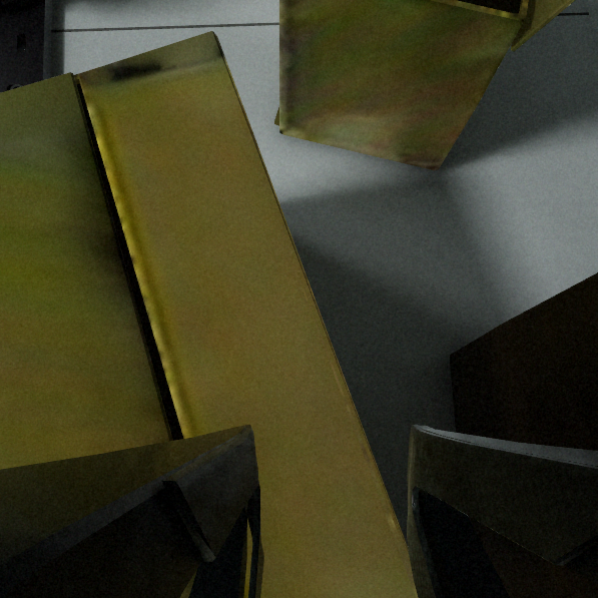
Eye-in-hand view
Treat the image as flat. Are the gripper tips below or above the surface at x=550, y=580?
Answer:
above
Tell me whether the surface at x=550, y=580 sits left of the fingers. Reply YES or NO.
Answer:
NO
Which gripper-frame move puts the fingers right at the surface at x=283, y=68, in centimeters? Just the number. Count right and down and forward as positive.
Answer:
[-0.6, -11.8, +20.1]
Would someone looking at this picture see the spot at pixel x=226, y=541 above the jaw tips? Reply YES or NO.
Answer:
NO
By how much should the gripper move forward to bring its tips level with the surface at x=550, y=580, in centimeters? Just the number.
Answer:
6.9
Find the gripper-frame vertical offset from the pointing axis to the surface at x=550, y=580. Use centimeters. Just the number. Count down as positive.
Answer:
+8.3
